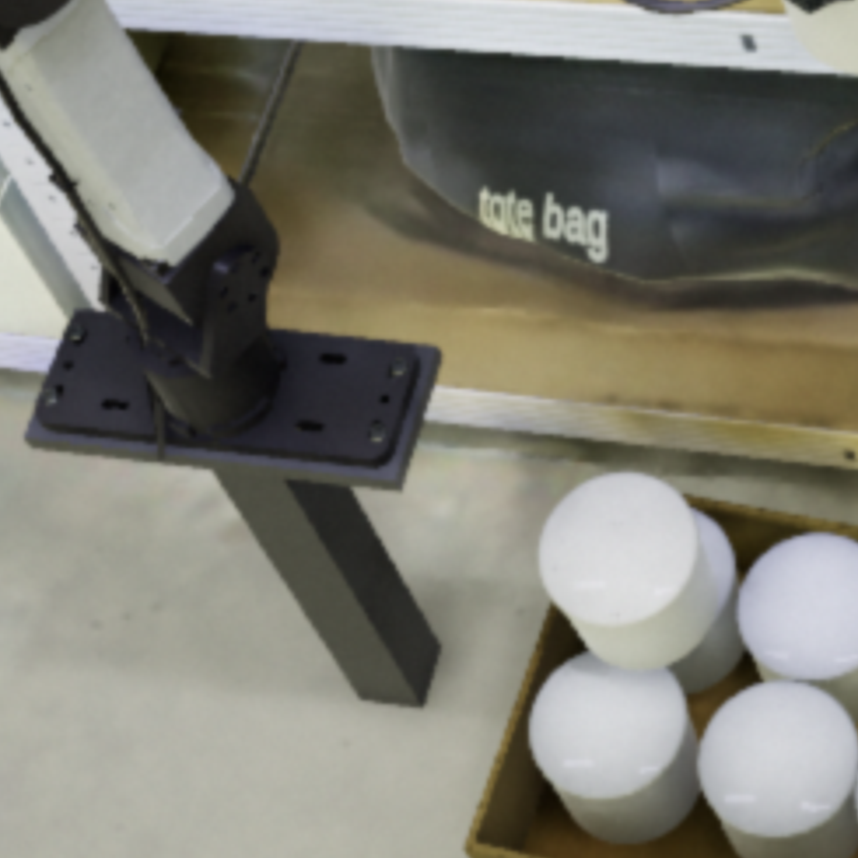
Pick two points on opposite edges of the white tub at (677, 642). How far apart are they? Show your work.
Physical span ≈ 8.0 cm
Opposite edges: (596, 654), (717, 586)
Span in pixels = √((717 - 596)² + (654 - 586)²) = 139 px
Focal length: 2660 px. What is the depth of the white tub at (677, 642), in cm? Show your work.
Distance = focal length × physical span / span in pixels = 2660 × 8.0 / 139 = 153.1 cm
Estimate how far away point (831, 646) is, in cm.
153.2
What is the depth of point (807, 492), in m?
1.697
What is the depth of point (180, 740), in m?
1.663
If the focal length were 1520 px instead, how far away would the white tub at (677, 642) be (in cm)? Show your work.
Distance = focal length × physical span / span in pixels = 1520 × 8.0 / 139 = 87.5 cm
